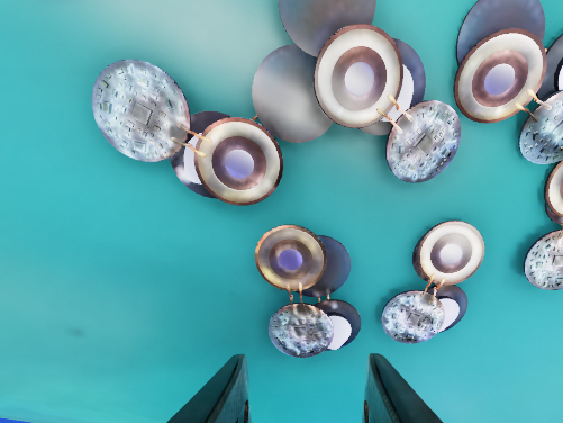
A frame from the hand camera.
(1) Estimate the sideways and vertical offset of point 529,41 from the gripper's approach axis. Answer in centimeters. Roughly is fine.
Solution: Right 6cm / up 8cm.
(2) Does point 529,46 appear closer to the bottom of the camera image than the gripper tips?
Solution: No.
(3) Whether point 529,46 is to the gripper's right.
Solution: Yes.
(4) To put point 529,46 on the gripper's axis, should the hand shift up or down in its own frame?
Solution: Up.
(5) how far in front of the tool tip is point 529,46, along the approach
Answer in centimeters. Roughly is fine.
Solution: Roughly 4cm.
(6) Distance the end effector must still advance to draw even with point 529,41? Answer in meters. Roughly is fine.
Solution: Roughly 0.04m.
